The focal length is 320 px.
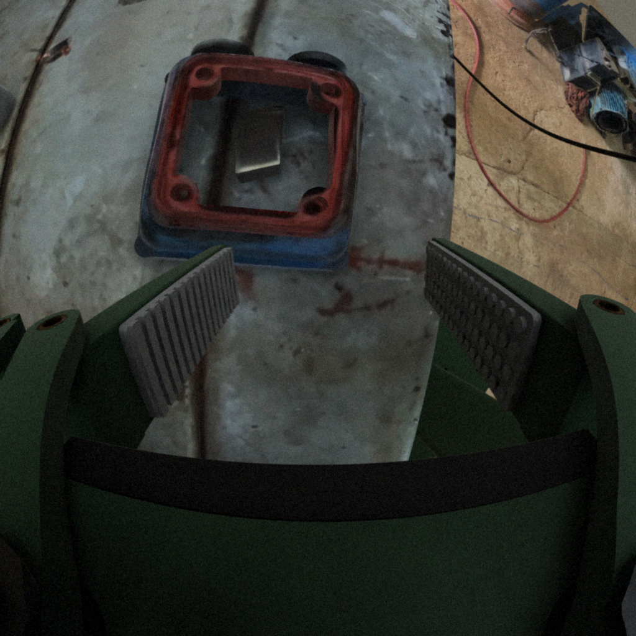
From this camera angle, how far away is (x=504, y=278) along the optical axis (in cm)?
6.2

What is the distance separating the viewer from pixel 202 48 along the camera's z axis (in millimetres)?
132

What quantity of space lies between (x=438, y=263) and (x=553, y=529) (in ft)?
0.304

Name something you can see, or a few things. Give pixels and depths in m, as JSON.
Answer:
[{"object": "small metal block", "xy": [261, 149], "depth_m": 0.176}]

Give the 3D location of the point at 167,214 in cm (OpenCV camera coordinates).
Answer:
(-7.4, -5.1, 13.7)

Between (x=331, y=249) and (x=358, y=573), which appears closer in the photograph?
(x=358, y=573)

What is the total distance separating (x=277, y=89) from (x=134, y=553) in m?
0.222

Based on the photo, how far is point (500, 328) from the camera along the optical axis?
0.058m

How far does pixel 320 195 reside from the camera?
154 mm

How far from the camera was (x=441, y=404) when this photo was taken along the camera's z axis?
56.8 centimetres

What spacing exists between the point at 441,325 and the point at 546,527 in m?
0.918

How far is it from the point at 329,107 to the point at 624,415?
181mm

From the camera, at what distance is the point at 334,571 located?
1.4 cm

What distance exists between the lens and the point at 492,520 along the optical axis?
16 mm

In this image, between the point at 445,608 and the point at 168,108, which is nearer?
the point at 445,608

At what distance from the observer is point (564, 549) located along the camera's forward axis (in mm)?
12

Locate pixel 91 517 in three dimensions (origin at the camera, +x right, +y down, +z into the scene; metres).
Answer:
(-0.017, 0.015, 0.016)
